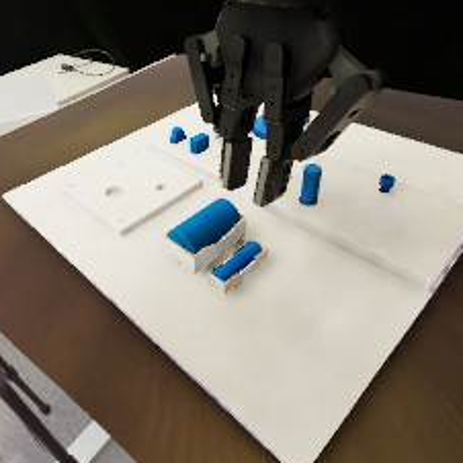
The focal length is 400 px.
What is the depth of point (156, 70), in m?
0.739
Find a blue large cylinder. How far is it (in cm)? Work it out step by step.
Pixel: (203, 232)
Edge pixels: (178, 245), (235, 208)
Apparent size = √((235 − 178)² + (245 − 208)²) = 68 px
Real size ≈ 6.0 cm
Distance from the camera = focal length × real size ÷ apparent size = 400 × 6.0 ÷ 68 = 35.3 cm
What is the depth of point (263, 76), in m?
0.237
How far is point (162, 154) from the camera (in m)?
0.481
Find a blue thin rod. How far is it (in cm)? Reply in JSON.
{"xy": [246, 257], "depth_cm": 31.8}
